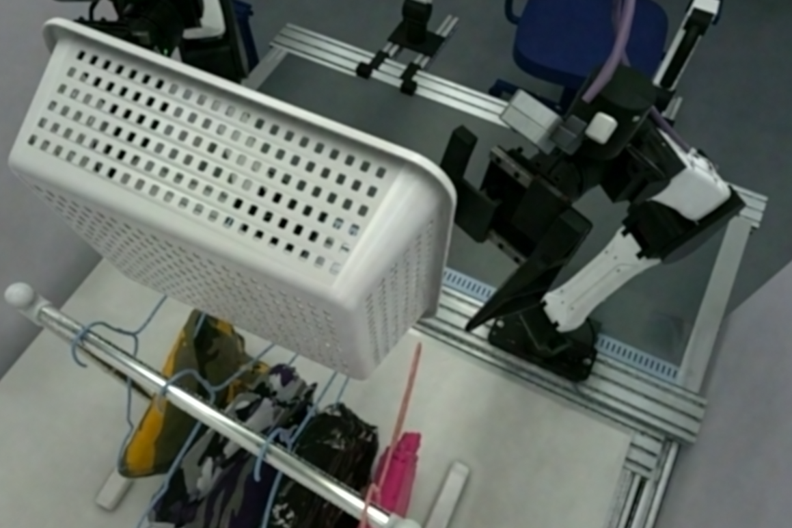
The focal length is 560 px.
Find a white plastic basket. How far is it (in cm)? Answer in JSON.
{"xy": [347, 291], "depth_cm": 36.4}
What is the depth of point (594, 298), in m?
0.852
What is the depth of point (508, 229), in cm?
51.6
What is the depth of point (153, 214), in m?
0.384
